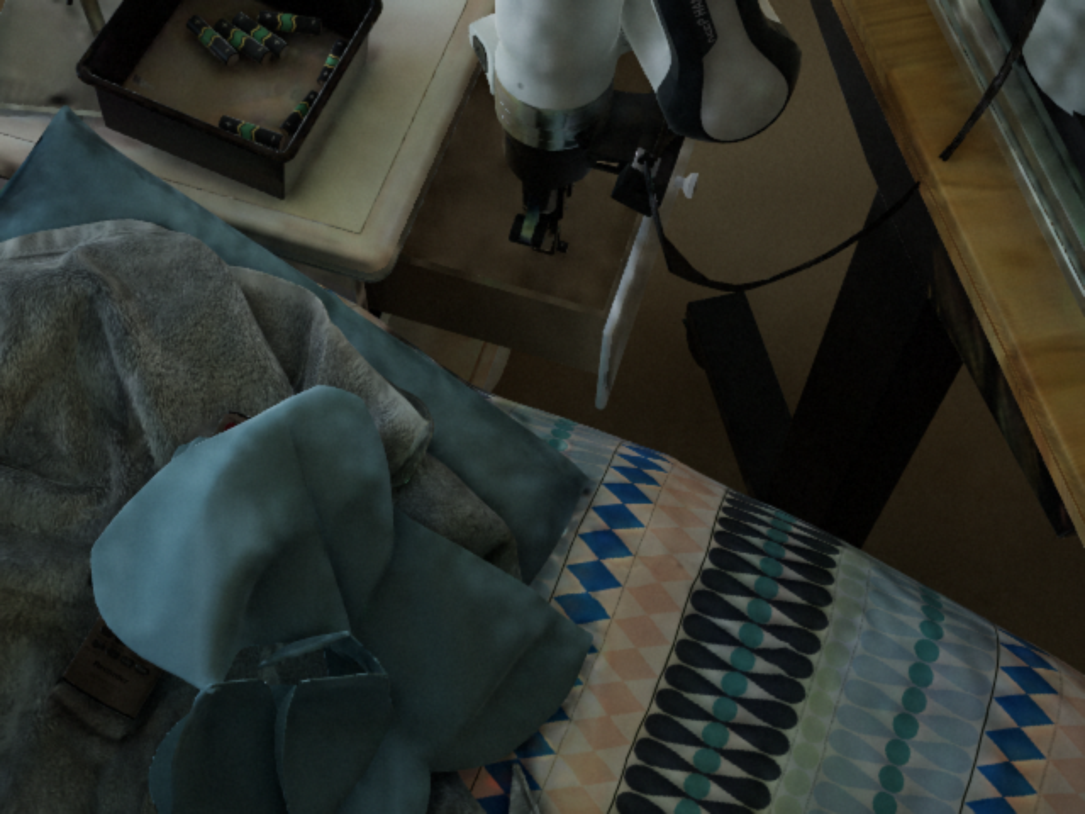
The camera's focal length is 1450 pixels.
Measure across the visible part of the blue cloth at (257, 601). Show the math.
Real size ≈ 24.7 cm
Endpoints: (144, 486), (430, 779)
Size in pixels = √((430 − 144)² + (779 − 486)²) = 409 px
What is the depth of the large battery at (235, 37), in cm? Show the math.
Real size ≈ 5.0 cm
Endpoints: (215, 23), (269, 60)
Size in pixels = √((269 − 215)² + (60 − 23)²) = 65 px
Depth = focal length × real size ÷ size in pixels = 1450 × 5.0 ÷ 65 = 111.5 cm
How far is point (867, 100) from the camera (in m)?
1.105
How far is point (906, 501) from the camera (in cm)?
175.0
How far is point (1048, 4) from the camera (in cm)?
92.9
